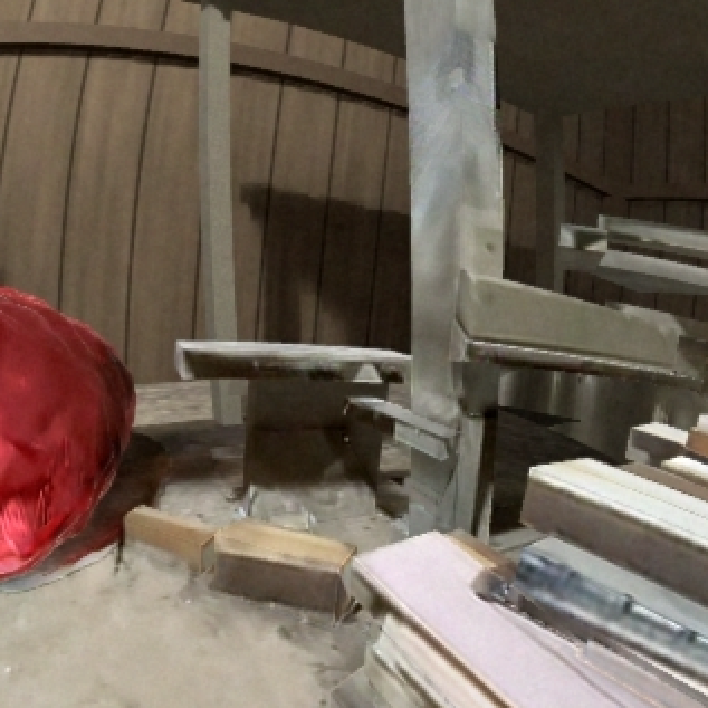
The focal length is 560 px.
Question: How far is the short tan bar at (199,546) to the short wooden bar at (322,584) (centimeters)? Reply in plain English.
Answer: Roughly 11.7 centimeters.

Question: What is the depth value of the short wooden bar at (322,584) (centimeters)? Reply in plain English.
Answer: I'd estimate 34.3 centimeters.

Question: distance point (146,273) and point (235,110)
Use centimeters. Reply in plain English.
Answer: Roughly 48.6 centimeters.

